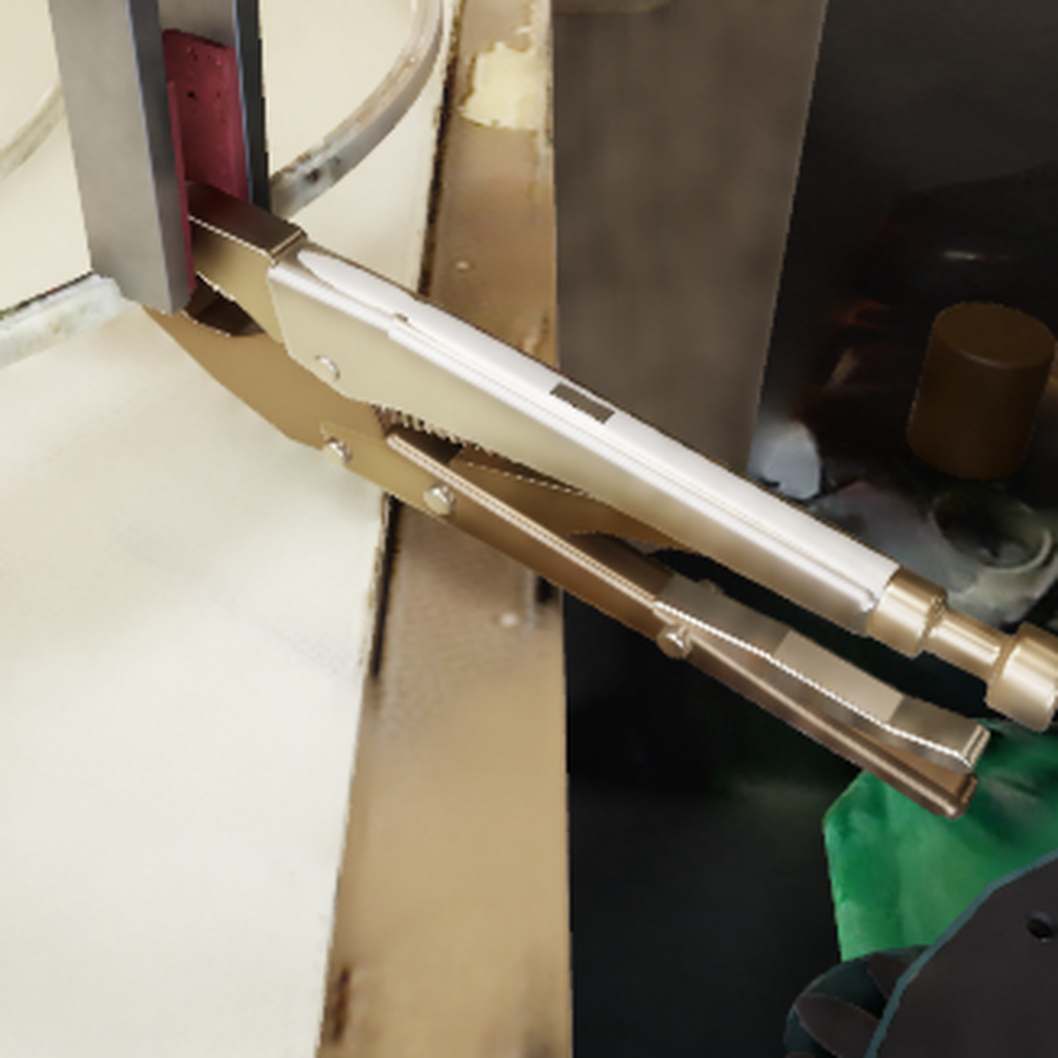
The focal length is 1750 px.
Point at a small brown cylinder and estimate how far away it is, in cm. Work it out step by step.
Pixel: (978, 412)
Edge pixels: (959, 478), (1002, 306)
Span in the image = sqrt((1002 - 959)**2 + (478 - 306)**2) = 177 px
Real span ~ 13.1 cm
Depth = focal length * real span / span in the image = 1750 * 13.1 / 177 = 129.5 cm
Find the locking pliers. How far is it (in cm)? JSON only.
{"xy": [470, 422], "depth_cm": 27.9}
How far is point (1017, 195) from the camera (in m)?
1.679
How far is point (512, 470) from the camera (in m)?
0.288
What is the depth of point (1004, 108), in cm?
184.9
